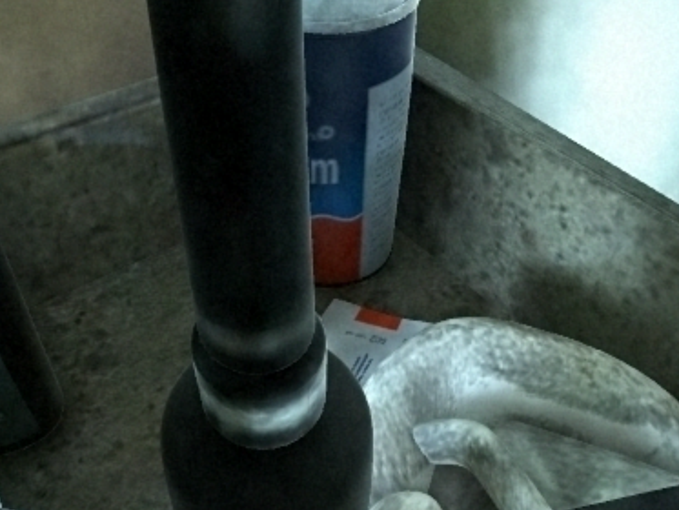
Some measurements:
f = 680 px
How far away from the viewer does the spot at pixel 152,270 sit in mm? 302 millimeters.
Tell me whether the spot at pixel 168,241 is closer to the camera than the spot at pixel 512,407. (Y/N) N.
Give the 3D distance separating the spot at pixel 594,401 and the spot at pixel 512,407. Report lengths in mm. 23 millimeters.
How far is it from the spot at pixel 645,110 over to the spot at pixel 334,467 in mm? 193 millimeters.
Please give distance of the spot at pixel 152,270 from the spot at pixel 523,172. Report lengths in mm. 163 millimeters.
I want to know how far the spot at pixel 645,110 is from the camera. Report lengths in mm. 220 millimeters.
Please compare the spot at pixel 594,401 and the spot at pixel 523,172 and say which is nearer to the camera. The spot at pixel 594,401.
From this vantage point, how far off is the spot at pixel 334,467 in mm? 67 millimeters.
